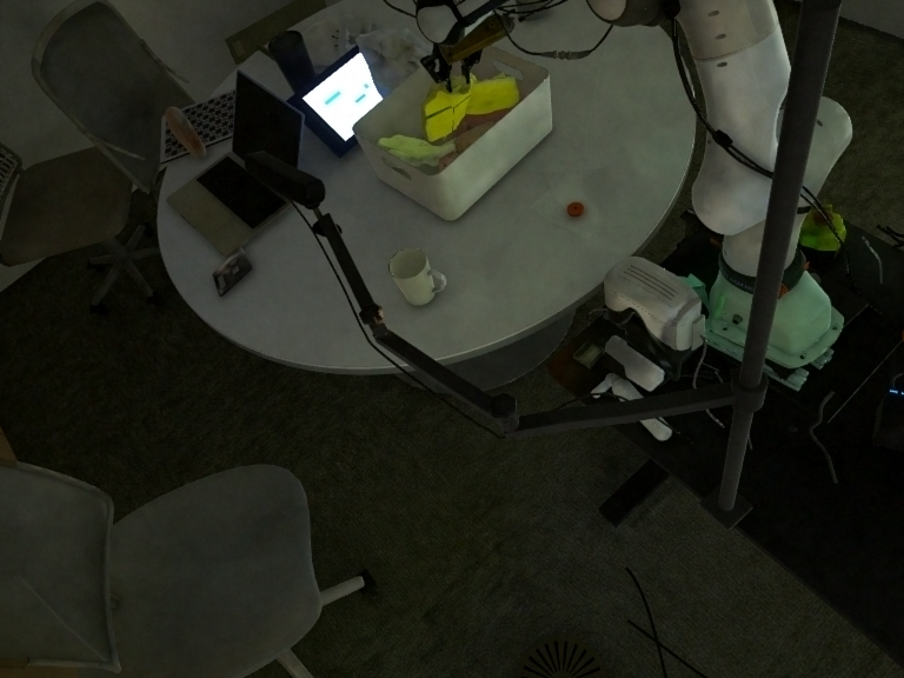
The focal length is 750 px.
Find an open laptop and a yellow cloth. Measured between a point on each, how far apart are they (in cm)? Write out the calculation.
Open laptop: at (228, 214), depth ≈ 187.2 cm
Yellow cloth: at (463, 99), depth ≈ 162.0 cm
Offset in the image plane ≈ 61.4 cm
Depth offset = 187.2 - 162.0 = 25.2 cm
Distance = √(offset in the image plane² + depth offset²) = √(61.4² + 25.2²) = 66.4 cm
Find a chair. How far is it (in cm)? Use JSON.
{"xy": [105, 52], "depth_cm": 232.4}
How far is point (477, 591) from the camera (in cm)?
196.7
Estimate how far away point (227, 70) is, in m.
3.207
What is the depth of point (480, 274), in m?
1.605
